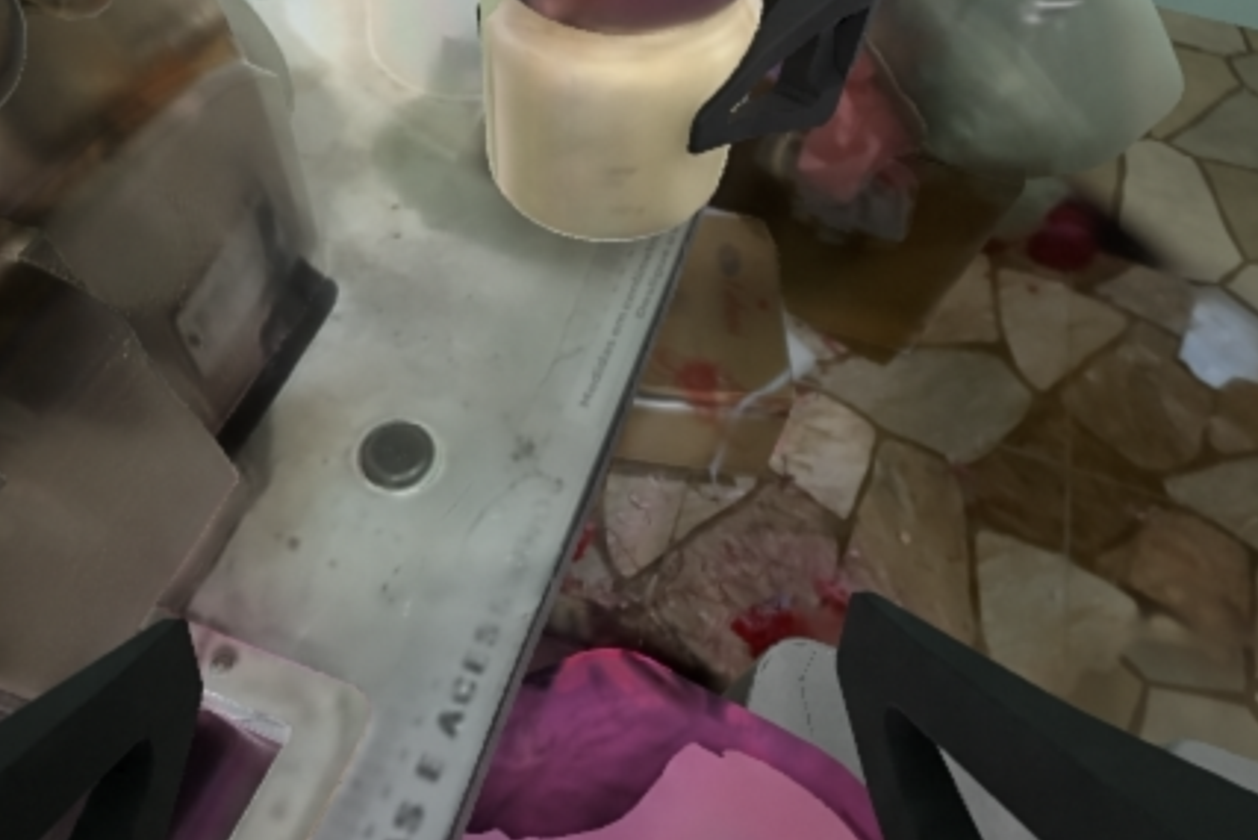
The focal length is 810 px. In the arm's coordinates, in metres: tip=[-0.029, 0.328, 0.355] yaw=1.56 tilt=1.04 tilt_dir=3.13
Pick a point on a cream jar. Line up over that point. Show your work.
Cream jar: at (573, 169)
Spot straight below the gripper: (515, 820)
Offset right in the image: about 0.017 m
Offset up in the image: about 0.176 m
Image right, in the arm's axes = (cos(yaw), sin(yaw)) = (cos(1.56), sin(1.56)) = (0.011, 1.000)
Image up, in the arm's axes = (-sin(yaw), cos(yaw)) = (-1.000, 0.011)
Move = offset right * image right + offset up * image up = 0.017 * (0.011, 1.000) + 0.176 * (-1.000, 0.011) = (-0.176, 0.019) m
New position = tip + move = (-0.029, 0.328) + (-0.176, 0.019) = (-0.205, 0.347) m
Distance to move = sqrt((-0.176)^2 + 0.019^2) = 0.177 m
Already lined up (within 0.02 m)? 0.177 >= 0.02, so no
